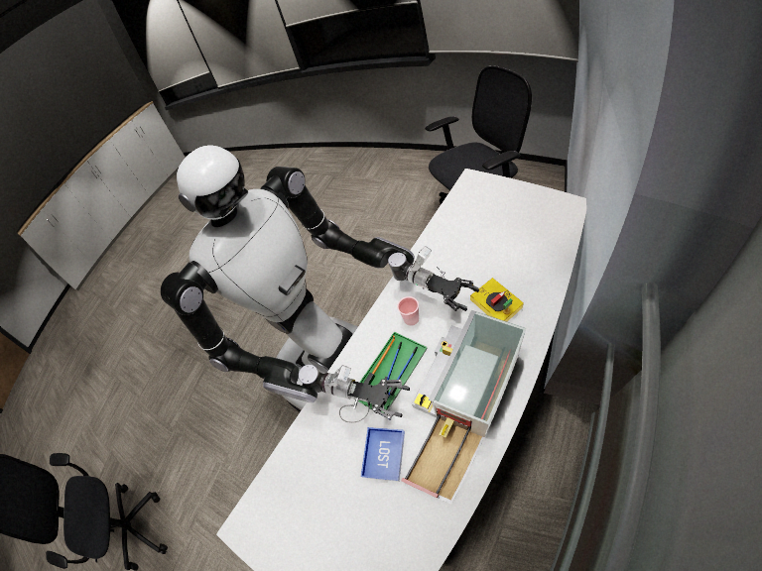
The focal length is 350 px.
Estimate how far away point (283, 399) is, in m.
1.880
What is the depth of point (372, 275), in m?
2.292
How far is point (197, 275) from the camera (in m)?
0.811
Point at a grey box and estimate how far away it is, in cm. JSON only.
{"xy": [473, 372], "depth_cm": 82.8}
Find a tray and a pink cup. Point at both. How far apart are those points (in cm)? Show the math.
Tray: pixel (389, 357), depth ≈ 108.0 cm
Pink cup: pixel (412, 315), depth ≈ 107.9 cm
Difference in the image plane ≈ 15.0 cm
Depth difference = 108.0 - 107.9 = 0.1 cm
Distance = sqrt(difference in the image plane^2 + depth difference^2) = sqrt(15.0^2 + 0.1^2) = 15.0 cm
